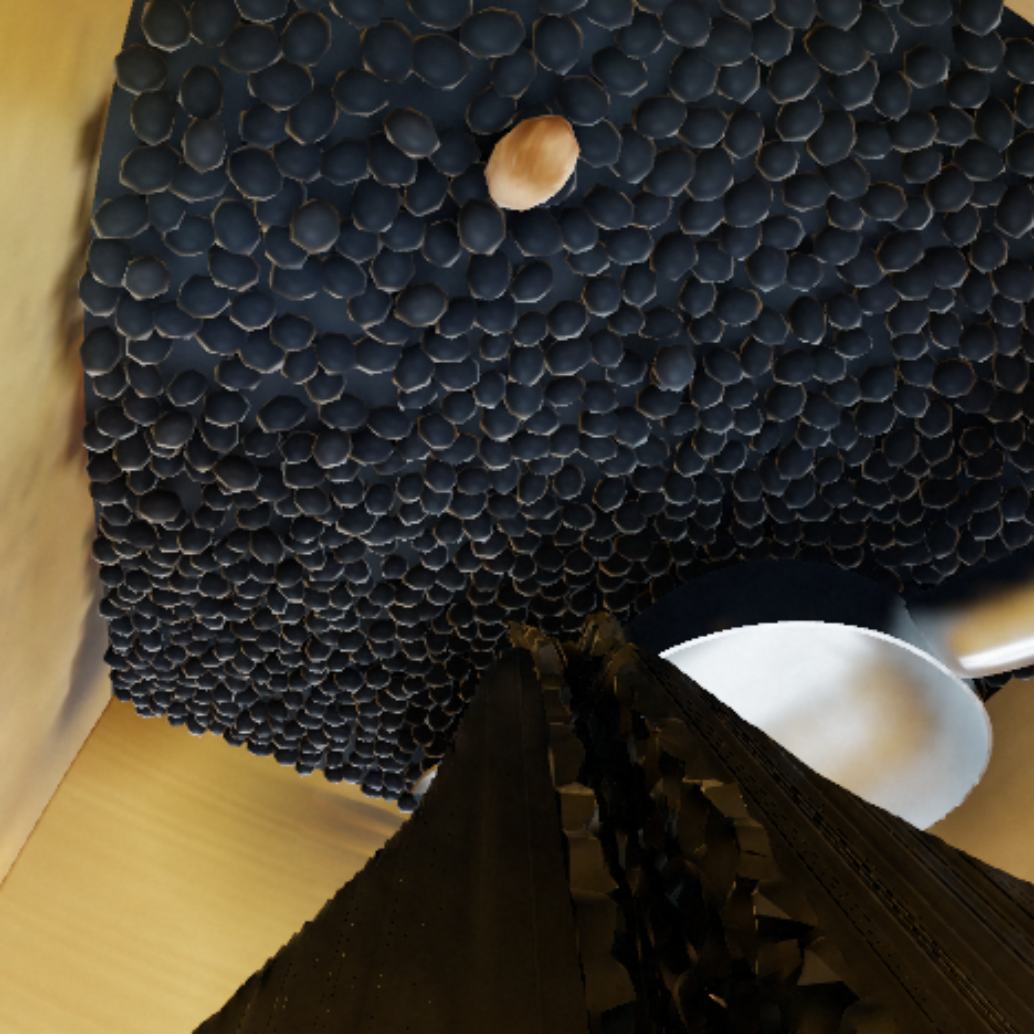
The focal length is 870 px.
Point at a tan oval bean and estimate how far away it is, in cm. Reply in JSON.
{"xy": [542, 142], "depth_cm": 11.6}
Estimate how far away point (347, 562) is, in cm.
20.5
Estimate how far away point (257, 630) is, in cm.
23.2
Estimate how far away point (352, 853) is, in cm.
26.7
